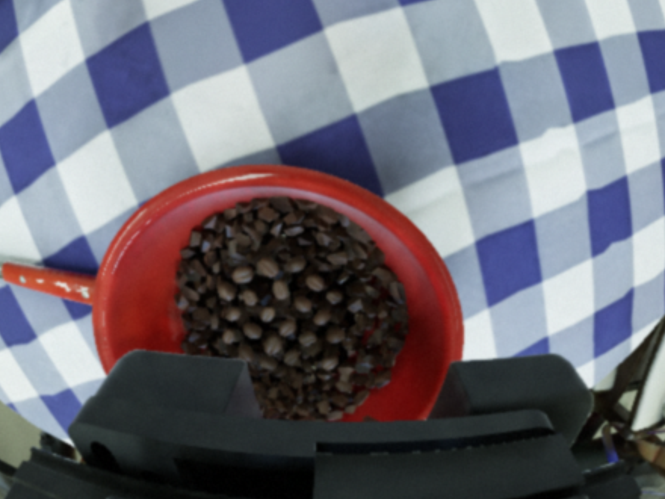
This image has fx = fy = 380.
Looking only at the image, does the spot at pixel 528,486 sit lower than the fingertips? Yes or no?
yes
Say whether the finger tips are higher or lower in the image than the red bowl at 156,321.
lower
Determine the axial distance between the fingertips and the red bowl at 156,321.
approximately 4.1 centimetres
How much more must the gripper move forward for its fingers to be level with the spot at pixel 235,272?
approximately 4.7 centimetres
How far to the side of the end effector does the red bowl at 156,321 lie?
left by 9.4 centimetres
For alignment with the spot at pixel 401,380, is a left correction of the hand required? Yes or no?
no
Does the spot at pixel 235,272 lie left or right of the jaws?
left
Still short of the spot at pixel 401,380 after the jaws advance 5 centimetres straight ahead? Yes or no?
no
